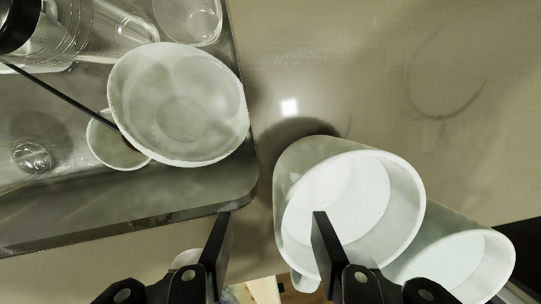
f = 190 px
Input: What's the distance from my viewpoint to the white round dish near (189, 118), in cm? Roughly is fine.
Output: 29cm.
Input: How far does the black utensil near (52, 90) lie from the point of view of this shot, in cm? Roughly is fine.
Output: Close to 23cm.
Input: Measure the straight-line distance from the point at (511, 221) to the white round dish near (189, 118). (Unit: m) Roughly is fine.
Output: My estimate is 0.43m.
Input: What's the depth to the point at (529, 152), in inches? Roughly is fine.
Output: Close to 8in.
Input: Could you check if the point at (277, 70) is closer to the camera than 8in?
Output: yes
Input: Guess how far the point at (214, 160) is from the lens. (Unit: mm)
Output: 229mm, roughly.
